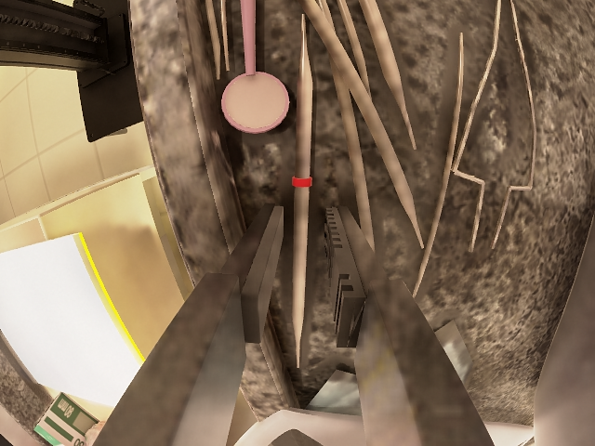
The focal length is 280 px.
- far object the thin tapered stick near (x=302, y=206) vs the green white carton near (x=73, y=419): the green white carton
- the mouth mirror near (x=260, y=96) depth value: 8.5 cm
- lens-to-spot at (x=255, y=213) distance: 10.6 cm
